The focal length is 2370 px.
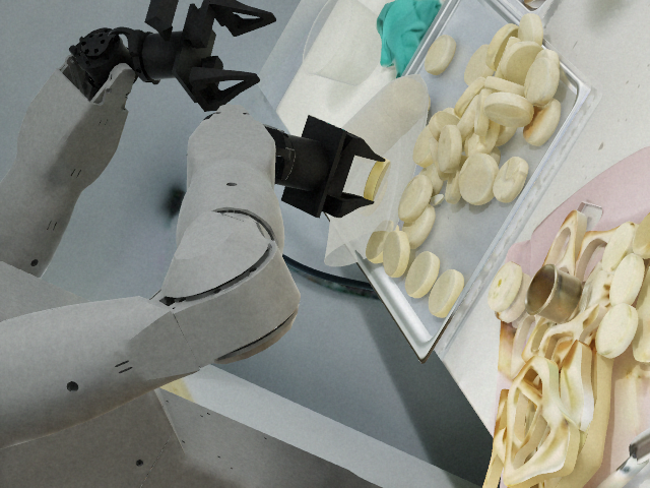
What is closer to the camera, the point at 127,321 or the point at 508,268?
the point at 127,321

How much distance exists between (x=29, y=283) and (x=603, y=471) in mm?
734

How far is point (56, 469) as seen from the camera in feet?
8.17

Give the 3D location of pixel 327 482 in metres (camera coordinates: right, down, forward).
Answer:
(0.003, 0.270, 2.694)

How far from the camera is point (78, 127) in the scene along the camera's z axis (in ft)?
9.56

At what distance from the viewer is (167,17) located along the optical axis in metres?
2.81

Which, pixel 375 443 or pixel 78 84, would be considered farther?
pixel 375 443

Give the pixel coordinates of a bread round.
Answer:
[373, 175]

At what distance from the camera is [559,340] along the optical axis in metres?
2.25

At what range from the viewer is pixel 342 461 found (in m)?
3.39

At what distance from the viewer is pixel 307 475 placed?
8.787 ft

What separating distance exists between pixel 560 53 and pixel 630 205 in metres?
0.31

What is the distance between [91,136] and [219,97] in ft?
0.60

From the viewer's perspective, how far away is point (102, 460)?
98.32 inches

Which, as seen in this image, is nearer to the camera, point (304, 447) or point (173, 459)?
point (173, 459)

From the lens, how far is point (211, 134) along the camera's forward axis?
8.104 feet

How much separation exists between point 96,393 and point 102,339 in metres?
0.05

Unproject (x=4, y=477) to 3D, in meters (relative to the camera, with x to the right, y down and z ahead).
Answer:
(-0.334, 0.243, 2.479)
